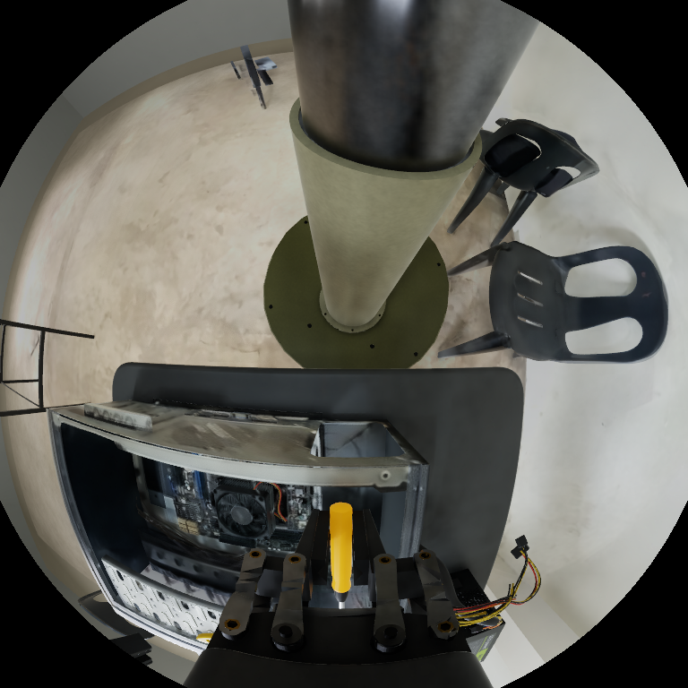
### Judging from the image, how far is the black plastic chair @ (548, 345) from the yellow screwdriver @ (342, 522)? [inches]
34.7

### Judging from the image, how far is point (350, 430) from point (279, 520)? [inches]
6.5

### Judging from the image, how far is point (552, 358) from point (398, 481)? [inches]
32.1

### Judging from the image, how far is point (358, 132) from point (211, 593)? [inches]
23.4

